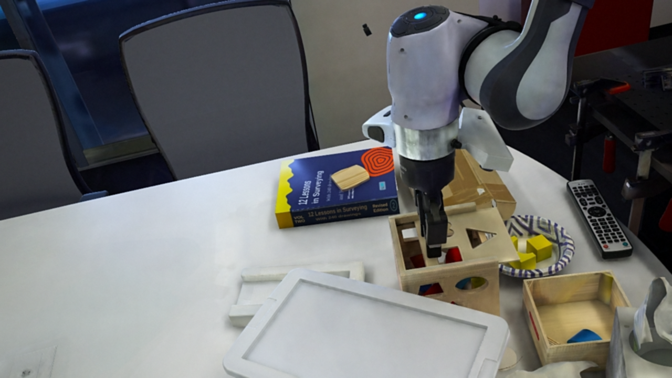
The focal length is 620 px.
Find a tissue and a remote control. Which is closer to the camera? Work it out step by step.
Tissue: at (659, 294), depth ≈ 72.6 cm
Remote control: at (602, 216), depth ≈ 107.6 cm
Depths: 72.6 < 107.6
Answer: tissue
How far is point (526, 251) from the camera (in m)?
1.056
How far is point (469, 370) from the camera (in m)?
0.750
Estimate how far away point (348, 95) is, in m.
2.766
